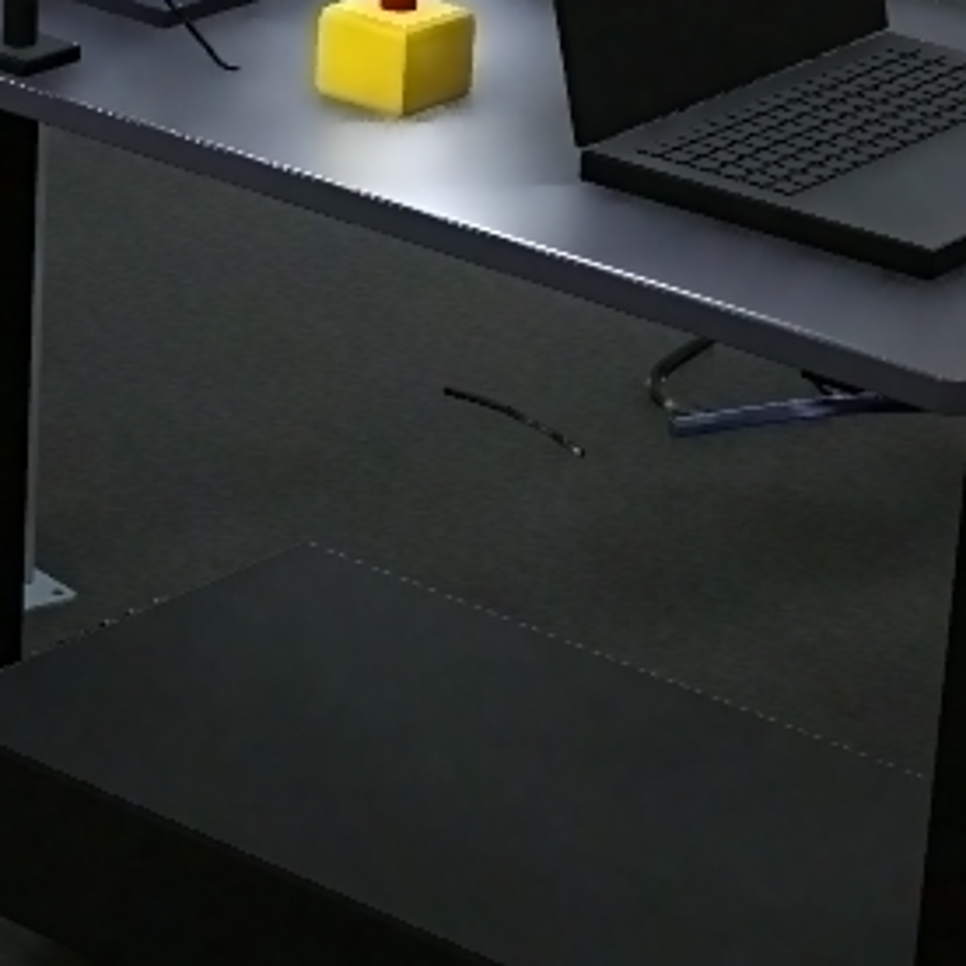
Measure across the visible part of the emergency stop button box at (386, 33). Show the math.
Physical size ≈ 10.0 cm
Edges: (318, 29), (475, 39)
Size in the image = √((475 - 318)² + (39 - 29)²) = 157 px
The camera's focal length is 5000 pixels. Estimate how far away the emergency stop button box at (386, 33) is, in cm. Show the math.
Distance = focal length · physical size / size in the image = 5000 · 10.0 / 157 = 318.5 cm
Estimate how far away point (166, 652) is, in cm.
362.9
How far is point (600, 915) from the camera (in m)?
3.27
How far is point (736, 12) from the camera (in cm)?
316.2
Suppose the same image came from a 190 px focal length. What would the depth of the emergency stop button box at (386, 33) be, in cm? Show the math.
Distance = focal length · physical size / size in the image = 190 · 10.0 / 157 = 12.1 cm
